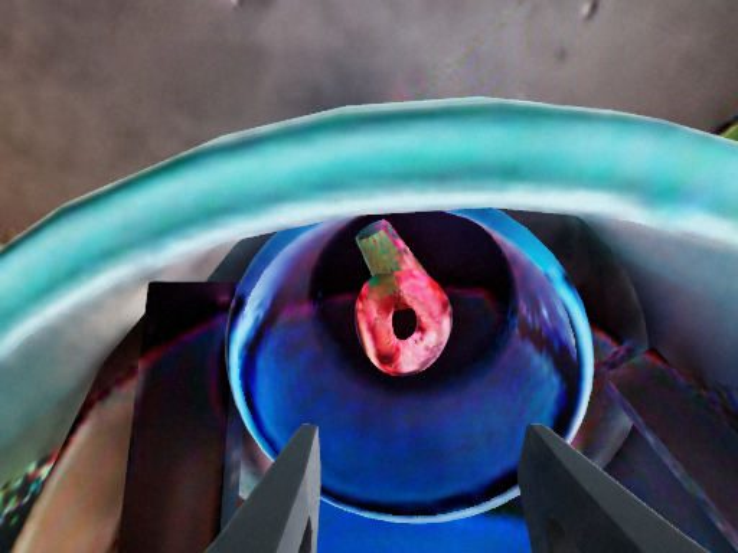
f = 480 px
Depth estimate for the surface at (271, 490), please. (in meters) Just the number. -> 0.065
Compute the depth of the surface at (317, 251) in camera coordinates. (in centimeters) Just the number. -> 15.2
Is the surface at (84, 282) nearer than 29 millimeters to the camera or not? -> No.
